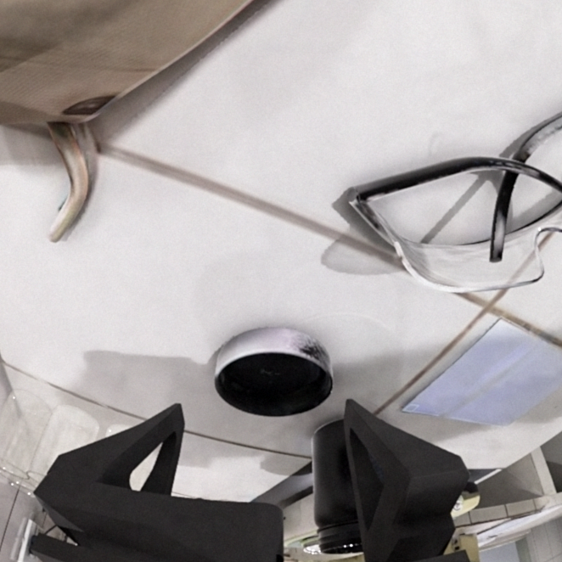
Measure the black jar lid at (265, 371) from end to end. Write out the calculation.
Actual size ≈ 6.0 cm
Edges: (215, 371), (332, 371)
Apparent size = 332 − 215 = 117 px
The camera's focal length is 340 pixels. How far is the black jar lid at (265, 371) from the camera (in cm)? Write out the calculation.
Depth = focal length × actual size ÷ apparent size = 340 × 6.0 ÷ 117 = 17.4 cm
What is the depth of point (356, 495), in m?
0.123
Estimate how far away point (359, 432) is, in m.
0.124
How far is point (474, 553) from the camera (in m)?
0.686
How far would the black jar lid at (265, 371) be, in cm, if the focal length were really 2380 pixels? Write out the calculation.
Depth = focal length × actual size ÷ apparent size = 2380 × 6.0 ÷ 117 = 122.1 cm
